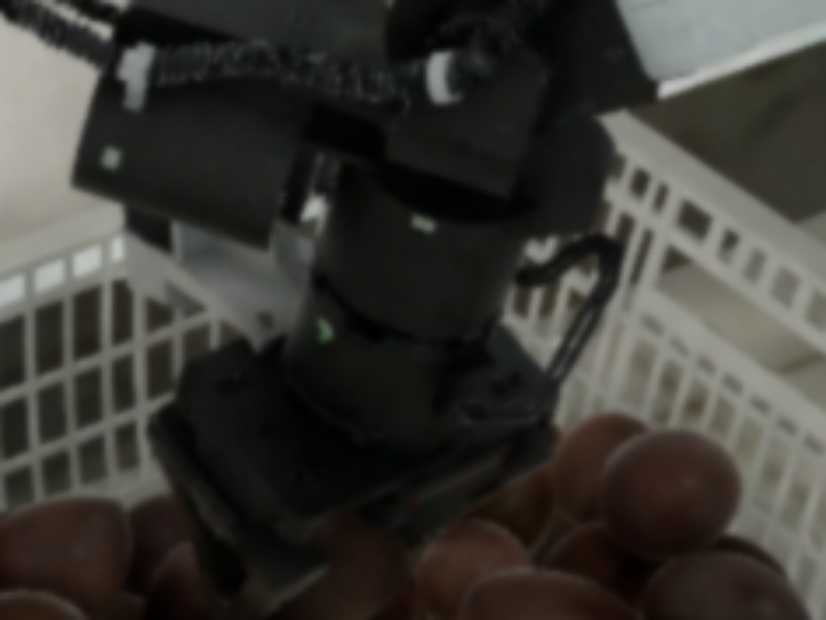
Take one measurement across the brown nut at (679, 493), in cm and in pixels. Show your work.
Real size ≈ 4.8 cm
Endpoints: (598, 493), (742, 493)
Size in pixels = 742 - 598 = 144 px
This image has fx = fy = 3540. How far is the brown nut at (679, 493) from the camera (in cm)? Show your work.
Distance from the camera = focal length × real size / size in pixels = 3540 × 4.8 / 144 = 118.0 cm
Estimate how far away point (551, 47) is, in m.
0.909
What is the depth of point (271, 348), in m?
1.054
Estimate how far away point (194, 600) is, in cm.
116.0
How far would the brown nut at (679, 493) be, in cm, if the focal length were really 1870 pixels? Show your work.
Distance from the camera = focal length × real size / size in pixels = 1870 × 4.8 / 144 = 62.3 cm
